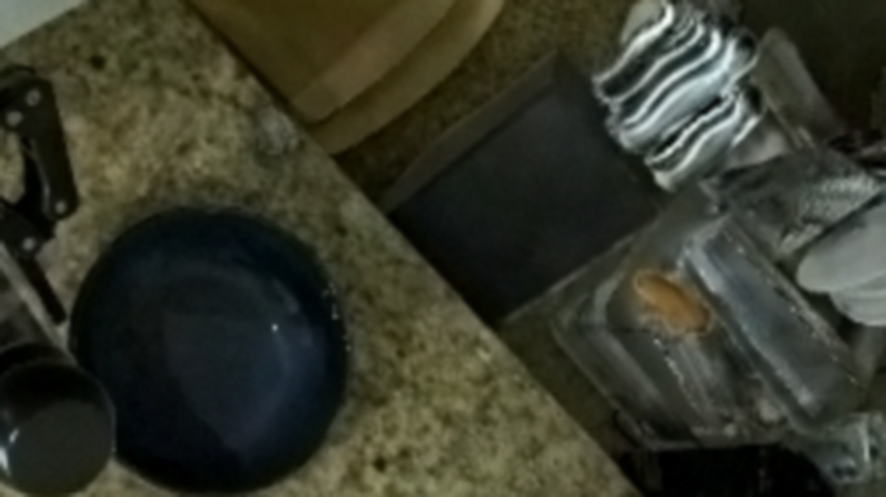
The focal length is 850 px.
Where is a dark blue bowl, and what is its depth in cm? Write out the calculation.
Pixel: (204, 299)
Endpoints: (159, 214), (273, 486)
Apparent span = √((273 − 159)² + (486 − 214)²) = 295 px
Actual span ≈ 18.0 cm
Depth = focal length × actual span / apparent span = 850 × 18.0 / 295 = 51.9 cm
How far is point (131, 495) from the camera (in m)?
0.517
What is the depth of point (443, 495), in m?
0.615
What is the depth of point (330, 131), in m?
0.744
